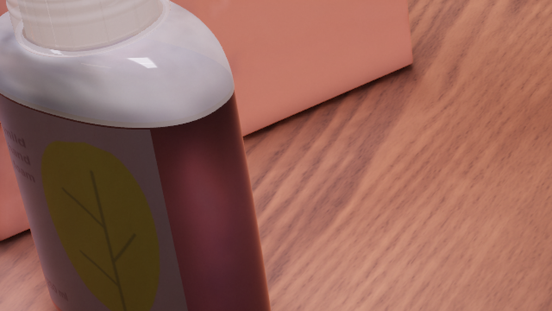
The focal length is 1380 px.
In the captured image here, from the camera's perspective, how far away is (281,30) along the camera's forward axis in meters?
0.509

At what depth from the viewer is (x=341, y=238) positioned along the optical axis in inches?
17.98

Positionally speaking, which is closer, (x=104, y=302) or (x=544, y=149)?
(x=104, y=302)

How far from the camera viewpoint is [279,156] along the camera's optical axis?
19.93 inches

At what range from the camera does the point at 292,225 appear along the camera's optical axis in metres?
0.467

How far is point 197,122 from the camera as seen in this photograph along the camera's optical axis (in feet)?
1.179

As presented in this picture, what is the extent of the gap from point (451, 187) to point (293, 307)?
7.9cm

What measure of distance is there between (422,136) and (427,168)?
0.022m

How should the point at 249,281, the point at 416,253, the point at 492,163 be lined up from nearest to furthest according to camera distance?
1. the point at 249,281
2. the point at 416,253
3. the point at 492,163

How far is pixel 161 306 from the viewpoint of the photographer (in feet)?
1.283

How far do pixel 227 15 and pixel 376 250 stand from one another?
0.346ft

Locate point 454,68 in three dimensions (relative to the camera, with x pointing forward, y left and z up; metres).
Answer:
(0.545, -0.071, 0.034)

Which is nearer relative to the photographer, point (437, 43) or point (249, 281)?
point (249, 281)

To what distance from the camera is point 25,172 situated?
398 mm

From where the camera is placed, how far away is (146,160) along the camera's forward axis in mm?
364

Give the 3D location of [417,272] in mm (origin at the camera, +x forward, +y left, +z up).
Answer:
(435, -45, -37)

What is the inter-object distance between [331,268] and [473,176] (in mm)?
67

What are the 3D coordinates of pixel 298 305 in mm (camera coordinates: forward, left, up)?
(429, -7, -47)

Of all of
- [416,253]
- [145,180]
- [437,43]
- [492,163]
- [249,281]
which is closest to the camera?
[145,180]

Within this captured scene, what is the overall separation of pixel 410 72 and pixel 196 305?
0.627ft

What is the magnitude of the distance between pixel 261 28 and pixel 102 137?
150 millimetres

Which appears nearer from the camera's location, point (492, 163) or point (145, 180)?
point (145, 180)

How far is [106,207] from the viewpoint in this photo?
37.9cm
